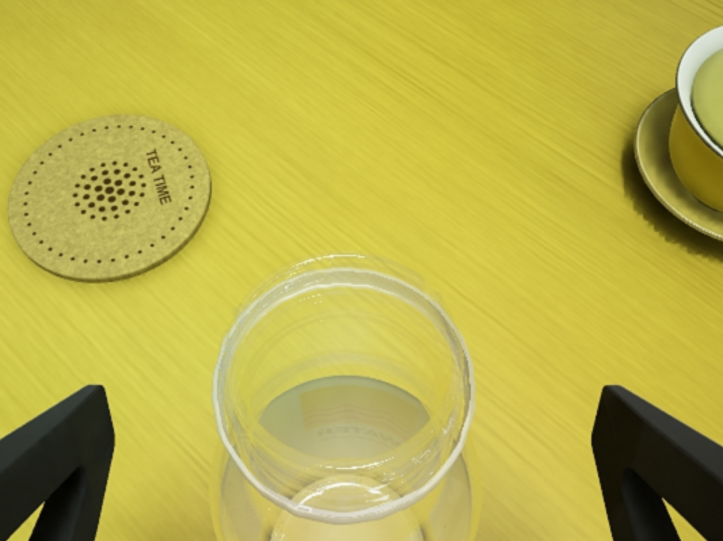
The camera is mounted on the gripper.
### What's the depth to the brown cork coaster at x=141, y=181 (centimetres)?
34.2 centimetres.

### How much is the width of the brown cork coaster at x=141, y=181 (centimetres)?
9.4 centimetres.

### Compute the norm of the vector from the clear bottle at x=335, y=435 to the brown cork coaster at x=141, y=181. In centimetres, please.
17.3 centimetres.

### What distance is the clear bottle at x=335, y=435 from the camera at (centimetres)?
23.4 centimetres.

